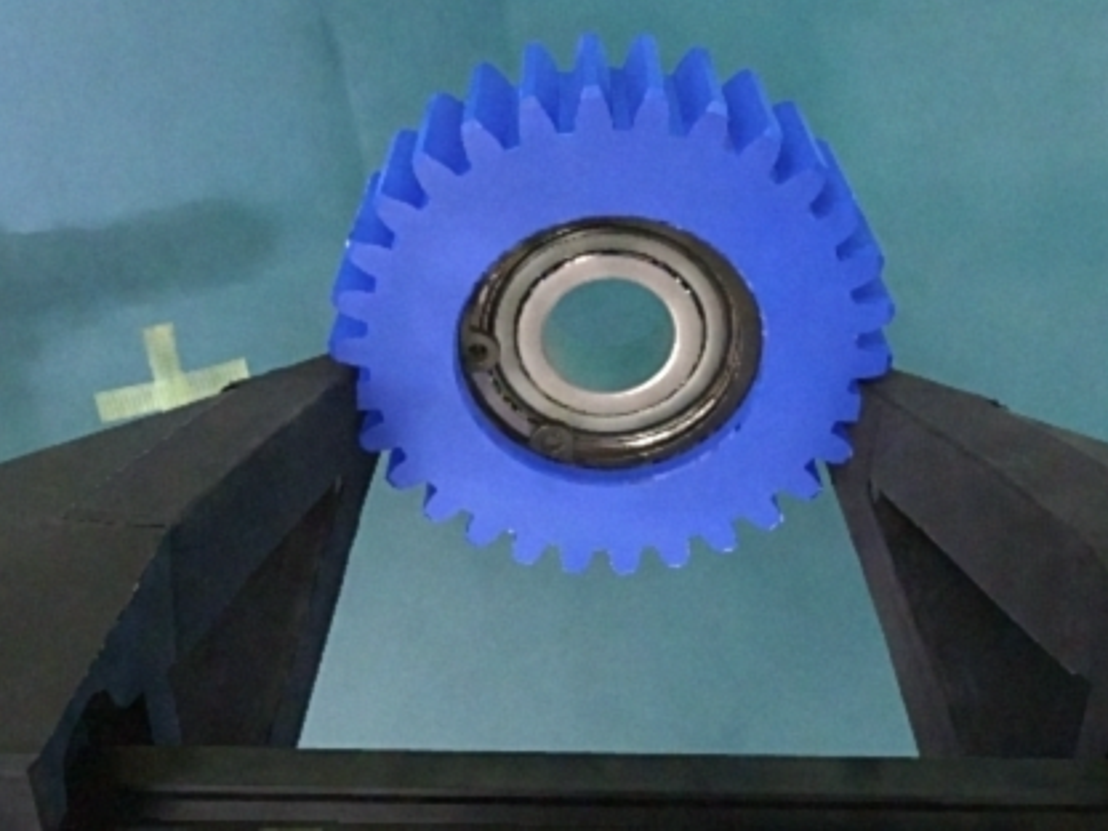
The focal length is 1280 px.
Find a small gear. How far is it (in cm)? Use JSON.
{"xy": [462, 286], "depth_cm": 14.0}
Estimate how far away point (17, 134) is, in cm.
21.3
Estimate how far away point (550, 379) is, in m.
0.151
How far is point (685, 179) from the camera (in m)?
0.134
